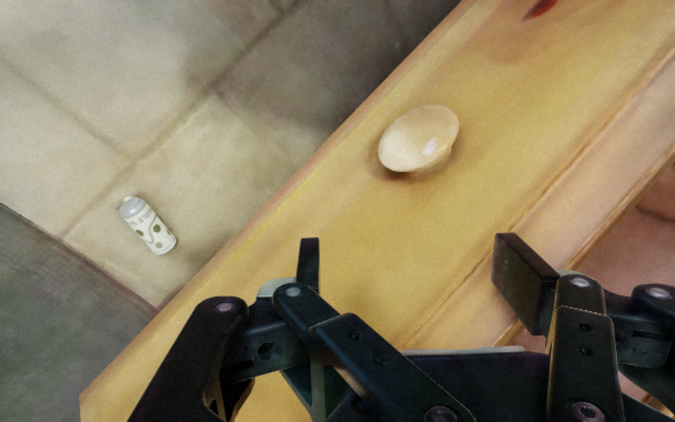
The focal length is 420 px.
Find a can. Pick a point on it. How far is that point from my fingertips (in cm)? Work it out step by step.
Where the fingertips would meet: at (404, 249), depth ≈ 17.2 cm
Can: at (146, 222), depth ≈ 61.7 cm
Forward = object depth − fingertip depth = 61.7 − 17.2 = 44.5 cm
Right of the fingertips ≈ -30.8 cm
Down from the fingertips ≈ 0.1 cm
Straight-line distance = √(forward² + right² + down²) = √(44.5² + (-30.8)² + 0.1²) = 54.1 cm
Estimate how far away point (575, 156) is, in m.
0.18
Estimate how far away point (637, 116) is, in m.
0.18
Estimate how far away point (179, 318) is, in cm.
26.6
